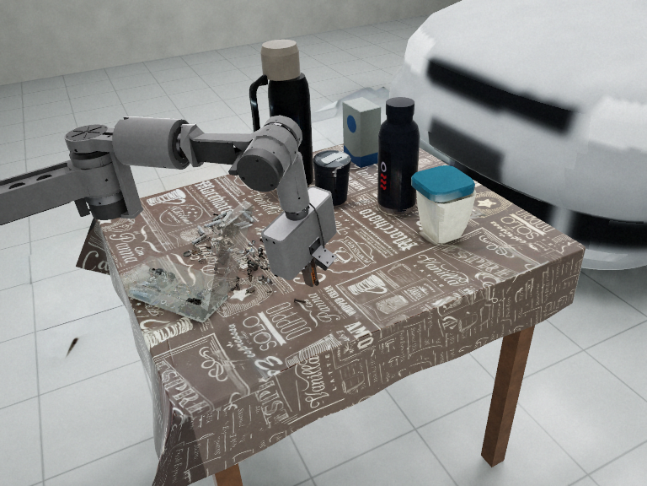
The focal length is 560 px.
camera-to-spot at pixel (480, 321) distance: 104.0 centimeters
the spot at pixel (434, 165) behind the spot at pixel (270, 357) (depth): 53.2 centimeters
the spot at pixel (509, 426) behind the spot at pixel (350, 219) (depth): 21.3 centimeters
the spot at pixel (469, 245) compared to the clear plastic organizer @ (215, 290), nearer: the clear plastic organizer @ (215, 290)
